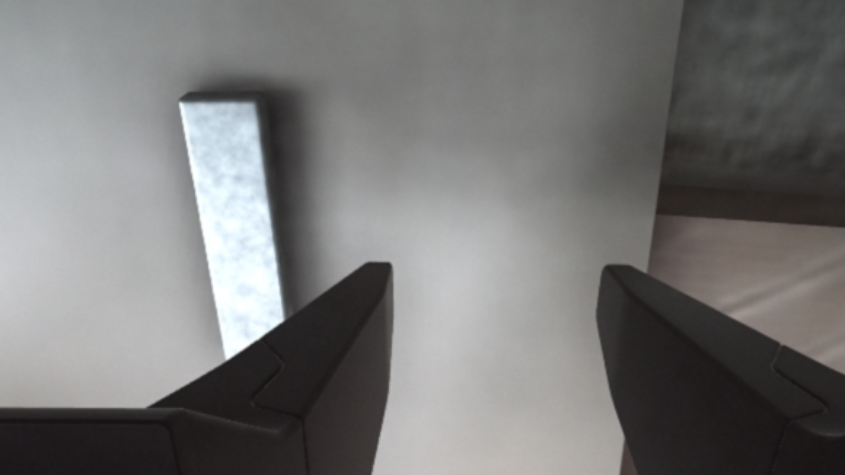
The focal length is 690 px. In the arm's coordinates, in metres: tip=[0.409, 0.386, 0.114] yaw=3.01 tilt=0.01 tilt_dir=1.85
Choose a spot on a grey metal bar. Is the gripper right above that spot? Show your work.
Grey metal bar: pixel (226, 213)
Spot straight below the gripper: (486, 231)
Gap right in the picture: about -0.048 m
Gap up in the picture: about 0.006 m
Picture right, in the arm's axes = (cos(yaw), sin(yaw)) = (cos(3.01), sin(3.01)) = (-0.991, 0.131)
Picture up, in the arm's axes = (-sin(yaw), cos(yaw)) = (-0.131, -0.991)
Move = gap right * picture right + gap up * picture up = -0.048 * (-0.991, 0.131) + 0.006 * (-0.131, -0.991) = (0.047, -0.012) m
Goal = tip + move = (0.409, 0.386) + (0.047, -0.012) = (0.456, 0.374) m
Length of the move = sqrt(0.047^2 + (-0.012)^2) = 0.049 m
Lined up (within 0.02 m)? 0.049 >= 0.02, so no
